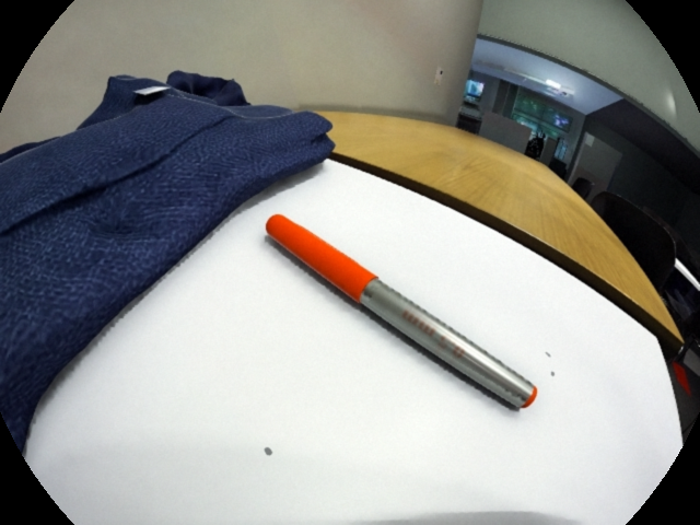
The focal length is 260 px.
### When you look at this photo, can you tell me which of the two, the point at column 368, row 245 or the point at column 127, row 329, is positioned farther away from the camera that took it?
The point at column 368, row 245.

### What's the distance to the navy blue sweater at column 80, row 214 from the camera position in inches?
It's 2.8 inches away.

### How much distance separates the camera from the point at column 229, row 173 in inches?
It's about 5.2 inches away.

### Given 2 inches, is the point at column 469, row 295 nearer the camera than that?
no

### Which object, the point at column 445, row 399 or the point at column 465, row 287, has more distance to the camera?
It would be the point at column 465, row 287.

